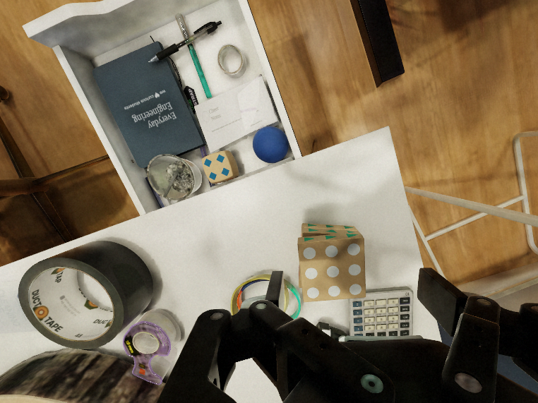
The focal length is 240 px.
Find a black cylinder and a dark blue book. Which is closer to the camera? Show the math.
Black cylinder: at (73, 317), depth ≈ 25.7 cm
Dark blue book: at (151, 106), depth ≈ 43.6 cm
Comparison: 25.7 < 43.6
Closer to the camera: black cylinder
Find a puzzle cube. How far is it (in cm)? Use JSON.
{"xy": [327, 258], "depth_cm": 20.5}
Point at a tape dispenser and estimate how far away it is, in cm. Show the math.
Location: (146, 357)
Endpoints: (134, 375), (167, 312)
Size in the image = √((167 - 134)² + (375 - 312)²) = 71 px
Actual size ≈ 7.9 cm
Depth = focal length · actual size / size in the image = 240 · 7.9 / 71 = 26.7 cm
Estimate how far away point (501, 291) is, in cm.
87.3
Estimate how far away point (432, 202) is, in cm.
100.2
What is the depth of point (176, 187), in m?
0.475
